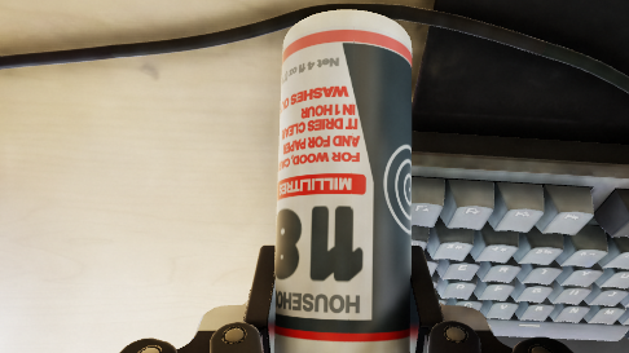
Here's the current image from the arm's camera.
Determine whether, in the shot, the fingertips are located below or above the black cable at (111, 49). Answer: Below.
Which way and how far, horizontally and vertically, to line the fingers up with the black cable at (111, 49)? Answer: 81 mm to the left, 63 mm up.
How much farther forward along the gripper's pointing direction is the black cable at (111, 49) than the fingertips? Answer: ~43 mm.
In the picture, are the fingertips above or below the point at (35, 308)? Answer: Above.
